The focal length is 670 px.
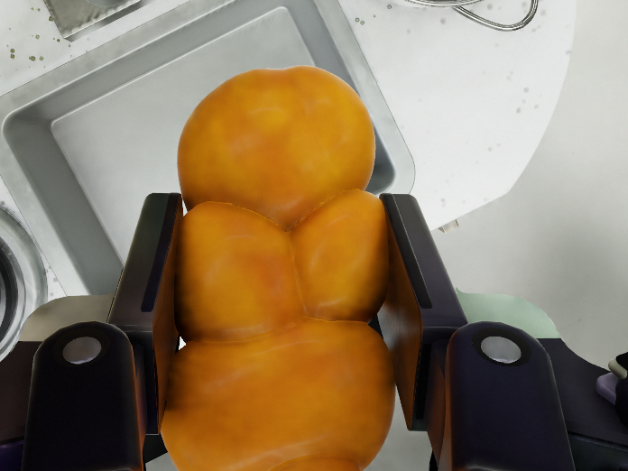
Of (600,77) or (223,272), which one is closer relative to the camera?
(223,272)

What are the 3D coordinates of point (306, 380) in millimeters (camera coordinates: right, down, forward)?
(-1, 22, 104)

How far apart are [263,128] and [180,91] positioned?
1.325ft

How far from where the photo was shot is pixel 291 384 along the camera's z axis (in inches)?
4.08

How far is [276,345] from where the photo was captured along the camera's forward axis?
0.106 metres

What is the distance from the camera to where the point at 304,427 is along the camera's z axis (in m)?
0.103

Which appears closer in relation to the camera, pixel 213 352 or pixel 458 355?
pixel 458 355

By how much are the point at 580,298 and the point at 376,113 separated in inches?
30.79

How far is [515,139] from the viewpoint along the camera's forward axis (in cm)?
46.2

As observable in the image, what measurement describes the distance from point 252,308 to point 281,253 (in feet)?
0.034

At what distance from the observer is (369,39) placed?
0.438 metres

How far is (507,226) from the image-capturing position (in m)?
1.072

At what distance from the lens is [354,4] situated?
0.432m

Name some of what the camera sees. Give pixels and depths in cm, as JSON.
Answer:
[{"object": "orange bread", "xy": [249, 231], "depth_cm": 11.0}]

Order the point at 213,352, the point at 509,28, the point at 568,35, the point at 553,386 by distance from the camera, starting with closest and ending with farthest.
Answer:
the point at 553,386
the point at 213,352
the point at 509,28
the point at 568,35

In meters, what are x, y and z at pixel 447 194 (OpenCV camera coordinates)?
(0.090, -0.029, 0.465)

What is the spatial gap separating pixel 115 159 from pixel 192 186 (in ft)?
1.343

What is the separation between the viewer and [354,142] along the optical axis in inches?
4.63
